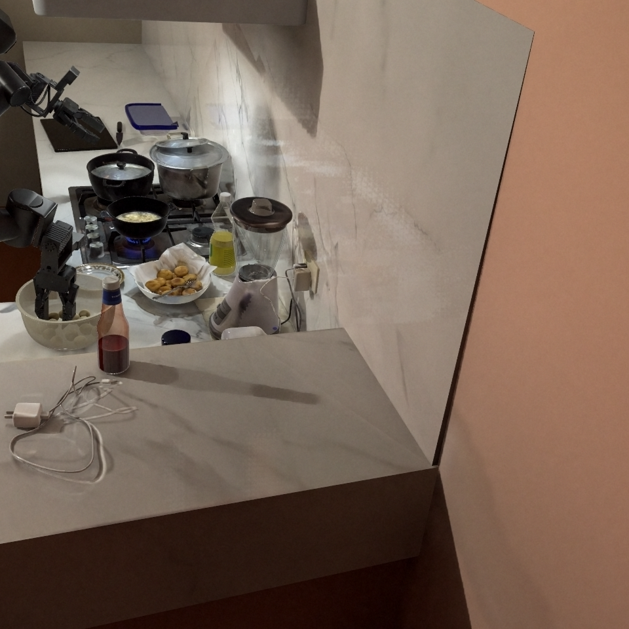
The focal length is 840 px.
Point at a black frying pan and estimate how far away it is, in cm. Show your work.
Location: (136, 211)
Edges: (103, 210), (166, 223)
Span in the image = √((166 − 103)² + (223 − 210)²) = 64 px
Actual span ≈ 18.4 cm
Distance from the camera = focal length × actual span / span in the image = 840 × 18.4 / 64 = 241.5 cm
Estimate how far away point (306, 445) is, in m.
1.550
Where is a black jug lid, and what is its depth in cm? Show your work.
Location: (261, 209)
Edges: (230, 207), (292, 219)
Span in the image = √((292 − 230)² + (219 − 207)²) = 63 px
Actual span ≈ 15.4 cm
Distance from the camera = focal length × actual span / span in the image = 840 × 15.4 / 63 = 205.3 cm
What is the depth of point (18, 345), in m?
2.060
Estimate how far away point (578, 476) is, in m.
1.135
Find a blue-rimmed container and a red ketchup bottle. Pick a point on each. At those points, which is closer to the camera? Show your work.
Blue-rimmed container: at (155, 120), depth ≈ 327.6 cm
Red ketchup bottle: at (108, 360), depth ≈ 164.0 cm
Depths: 164.0 < 327.6
Closer to the camera: red ketchup bottle
